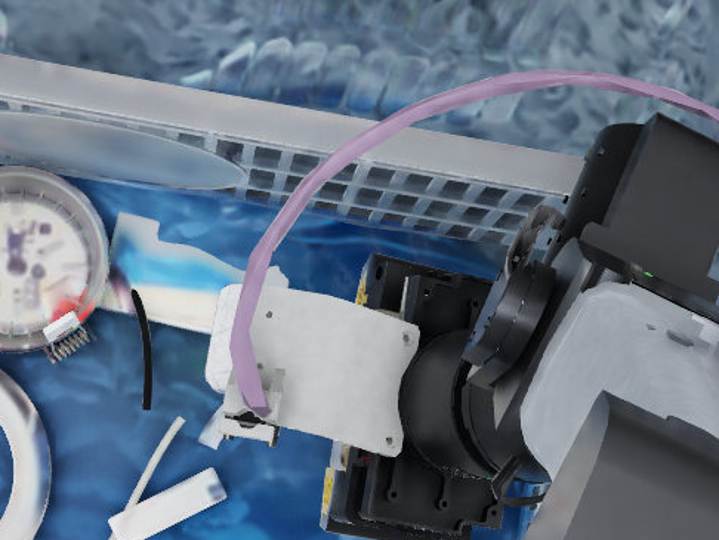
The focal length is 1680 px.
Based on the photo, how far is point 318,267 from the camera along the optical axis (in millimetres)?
813

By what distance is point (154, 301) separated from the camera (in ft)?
2.64

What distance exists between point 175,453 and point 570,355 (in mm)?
375

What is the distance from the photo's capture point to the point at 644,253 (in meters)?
0.56

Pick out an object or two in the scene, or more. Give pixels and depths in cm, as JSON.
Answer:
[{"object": "small white connector", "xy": [191, 497], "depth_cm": 78.7}]

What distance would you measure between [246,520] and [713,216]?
12.43 inches

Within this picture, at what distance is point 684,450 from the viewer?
289 mm

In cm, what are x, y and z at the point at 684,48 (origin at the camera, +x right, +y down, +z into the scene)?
(16.4, -11.2, 85.6)

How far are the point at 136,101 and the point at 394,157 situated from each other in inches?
4.19

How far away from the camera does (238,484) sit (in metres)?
0.80

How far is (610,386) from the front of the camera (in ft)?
1.38

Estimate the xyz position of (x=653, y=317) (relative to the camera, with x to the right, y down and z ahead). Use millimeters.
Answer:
(78, 13, 450)

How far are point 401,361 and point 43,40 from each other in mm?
283

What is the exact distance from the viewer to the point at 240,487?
0.80m

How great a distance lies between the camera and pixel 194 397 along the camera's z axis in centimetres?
80.6
